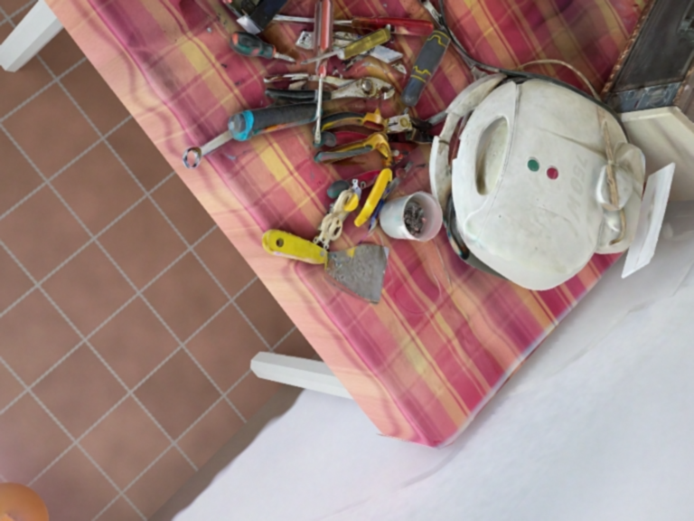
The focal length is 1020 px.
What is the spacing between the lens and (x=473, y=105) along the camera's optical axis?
1.481m

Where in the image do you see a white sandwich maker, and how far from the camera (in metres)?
[504, 187], 1.418 metres

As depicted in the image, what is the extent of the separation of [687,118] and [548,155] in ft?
0.706

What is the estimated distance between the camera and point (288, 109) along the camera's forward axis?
1.362 meters

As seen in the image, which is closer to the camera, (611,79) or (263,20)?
(263,20)

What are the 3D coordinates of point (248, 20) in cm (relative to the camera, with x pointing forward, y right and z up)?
(133.2, -12.8, 31.4)

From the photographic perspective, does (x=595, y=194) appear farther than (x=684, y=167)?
No

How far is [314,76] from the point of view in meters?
1.405

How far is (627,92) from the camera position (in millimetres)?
1567

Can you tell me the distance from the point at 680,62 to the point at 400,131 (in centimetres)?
43.7

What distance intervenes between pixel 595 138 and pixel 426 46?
0.279 metres

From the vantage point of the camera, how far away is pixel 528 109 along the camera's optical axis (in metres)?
1.449

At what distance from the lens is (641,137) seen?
1.545 metres

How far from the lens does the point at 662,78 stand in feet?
4.985

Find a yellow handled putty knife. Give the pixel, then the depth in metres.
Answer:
(365, 281), 1.442 metres

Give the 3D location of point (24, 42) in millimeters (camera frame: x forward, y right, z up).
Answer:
(1696, -537, 364)

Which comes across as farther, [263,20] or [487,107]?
[487,107]

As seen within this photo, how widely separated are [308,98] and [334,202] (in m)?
0.147

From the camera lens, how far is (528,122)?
1442mm
